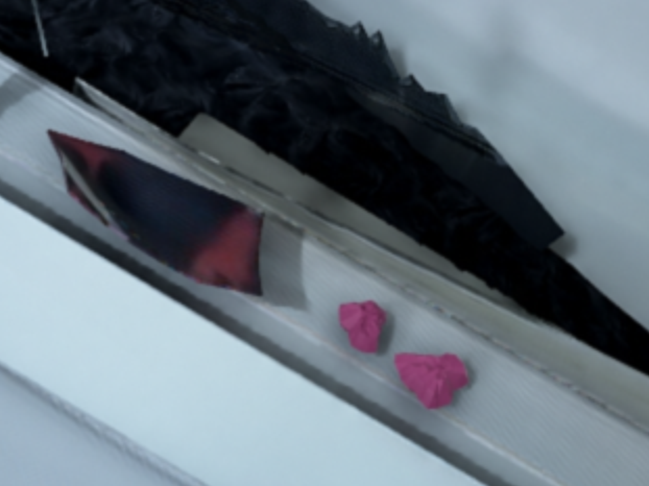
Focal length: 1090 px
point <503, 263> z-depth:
56.6 centimetres
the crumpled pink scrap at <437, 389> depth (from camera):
29.8 centimetres
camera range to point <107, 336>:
26.7 centimetres
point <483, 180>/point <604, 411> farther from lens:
point <483, 180>
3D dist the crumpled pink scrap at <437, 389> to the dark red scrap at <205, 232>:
7.6 centimetres
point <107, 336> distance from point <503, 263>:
33.3 centimetres
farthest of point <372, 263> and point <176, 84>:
point <176, 84>
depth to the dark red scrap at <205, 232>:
29.2 centimetres
